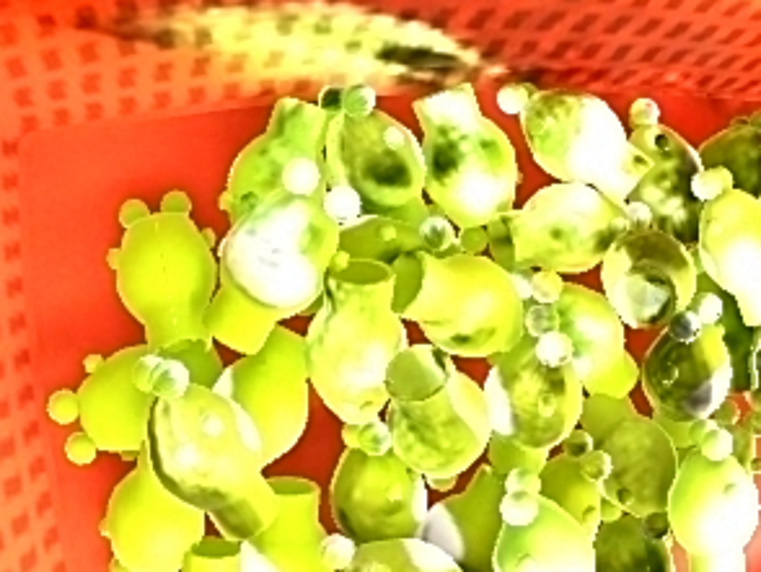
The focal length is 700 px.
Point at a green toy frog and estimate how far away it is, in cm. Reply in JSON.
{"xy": [537, 534], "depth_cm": 19.8}
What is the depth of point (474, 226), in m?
0.236
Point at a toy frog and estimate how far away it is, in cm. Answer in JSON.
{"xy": [550, 379], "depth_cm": 20.6}
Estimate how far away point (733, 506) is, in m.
0.212
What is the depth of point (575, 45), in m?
0.219
